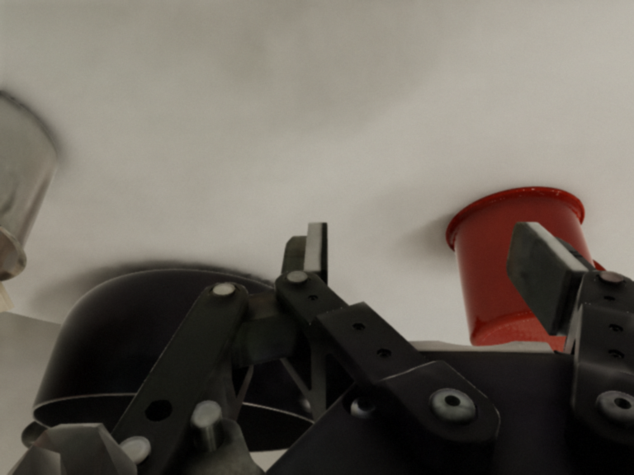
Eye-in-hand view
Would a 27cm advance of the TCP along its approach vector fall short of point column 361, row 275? No
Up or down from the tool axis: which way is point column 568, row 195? Down
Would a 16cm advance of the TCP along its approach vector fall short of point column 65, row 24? No
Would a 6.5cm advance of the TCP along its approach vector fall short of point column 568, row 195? Yes
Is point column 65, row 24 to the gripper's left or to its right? left
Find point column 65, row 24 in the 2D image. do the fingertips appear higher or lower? Lower
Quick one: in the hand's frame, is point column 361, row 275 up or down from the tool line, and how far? 12.0cm down
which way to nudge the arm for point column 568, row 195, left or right right
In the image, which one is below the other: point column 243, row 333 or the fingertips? Point column 243, row 333
